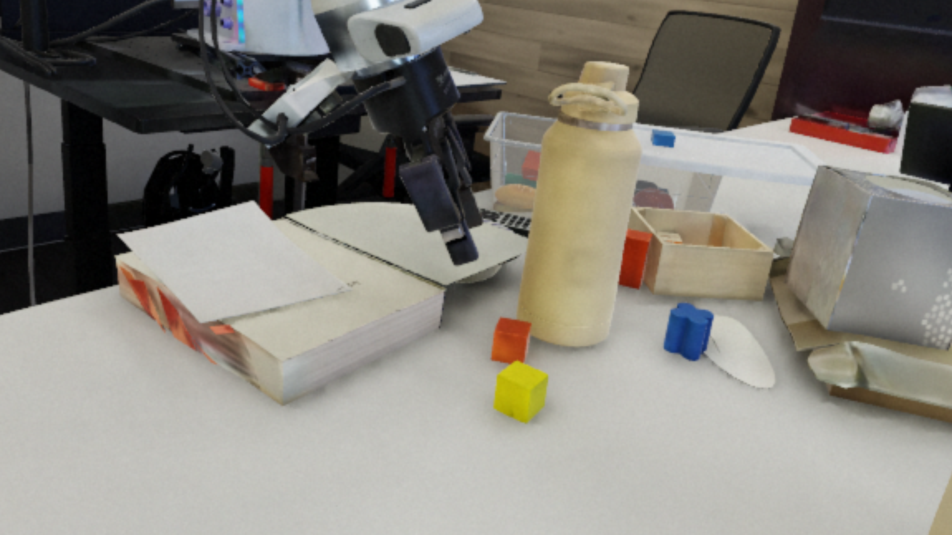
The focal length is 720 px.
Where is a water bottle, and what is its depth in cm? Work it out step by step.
Location: (591, 232)
Edges: (556, 344), (596, 122)
Apparent size = sqrt((596 - 556)^2 + (344 - 122)^2) = 226 px
Physical size: about 20.9 cm
Depth = focal length * physical size / apparent size = 720 * 20.9 / 226 = 66.6 cm
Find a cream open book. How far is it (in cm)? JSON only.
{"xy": [345, 333], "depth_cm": 57.7}
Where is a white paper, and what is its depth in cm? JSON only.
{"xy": [235, 264], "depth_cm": 67.1}
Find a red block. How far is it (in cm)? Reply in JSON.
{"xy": [512, 351], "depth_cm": 63.3}
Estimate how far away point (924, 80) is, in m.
1.974
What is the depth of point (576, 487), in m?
0.492
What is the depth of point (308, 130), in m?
0.505
